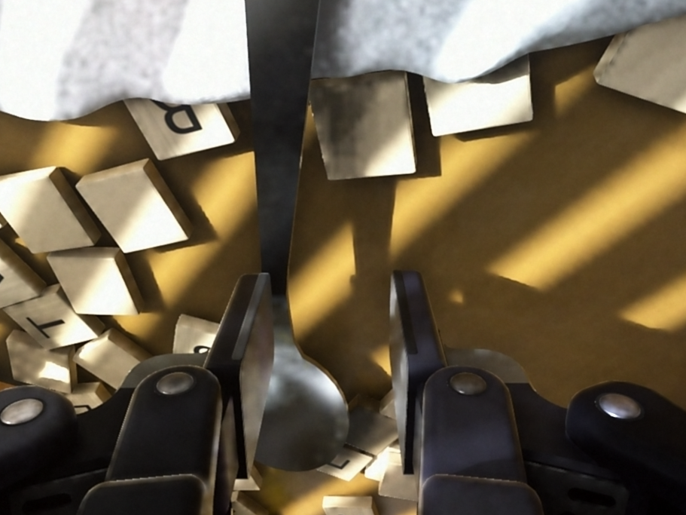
<question>Less than 0.054 m between the lens and the metal spoon at x=279, y=103?</question>
<answer>nope</answer>
<question>How far away from the viewer does the blank tile at x=41, y=215 sit in m? Number only.</question>
<answer>0.136</answer>
<question>Distance between the blank tile at x=41, y=215 and the spot at pixel x=157, y=152 please
Measure in m. Number only.</question>
<answer>0.037</answer>
